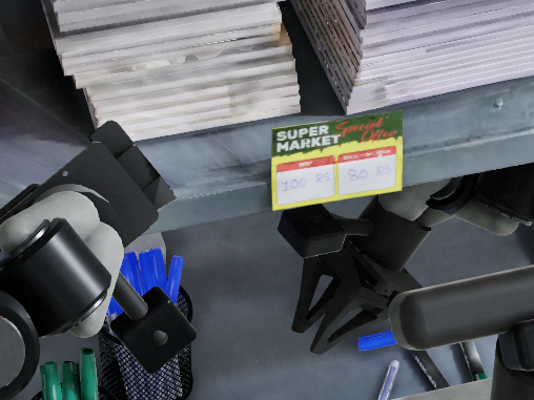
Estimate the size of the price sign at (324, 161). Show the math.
True span ≈ 10.0 cm
Edges: (272, 169), (402, 150)
Apparent span = √((402 - 272)² + (169 - 150)²) = 131 px
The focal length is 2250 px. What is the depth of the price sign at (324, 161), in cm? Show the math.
Depth = focal length × true span / apparent span = 2250 × 10.0 / 131 = 171.8 cm
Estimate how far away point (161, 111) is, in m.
1.680
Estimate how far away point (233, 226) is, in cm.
217.0
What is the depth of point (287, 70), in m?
1.698
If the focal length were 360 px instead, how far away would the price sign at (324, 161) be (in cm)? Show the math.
Depth = focal length × true span / apparent span = 360 × 10.0 / 131 = 27.5 cm
